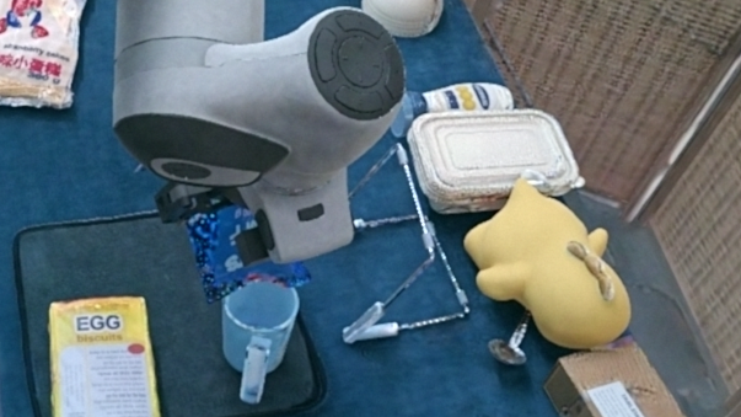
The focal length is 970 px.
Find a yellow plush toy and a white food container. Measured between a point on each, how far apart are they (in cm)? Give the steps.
Yellow plush toy: at (570, 299), depth ≈ 100.1 cm
White food container: at (533, 143), depth ≈ 117.3 cm
Offset in the image plane ≈ 19.1 cm
Depth offset = 117.3 − 100.1 = 17.2 cm
Straight-line distance = √(offset in the image plane² + depth offset²) = √(19.1² + 17.2²) = 25.7 cm
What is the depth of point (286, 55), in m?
0.574
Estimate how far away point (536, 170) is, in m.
1.146
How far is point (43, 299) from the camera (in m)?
1.073
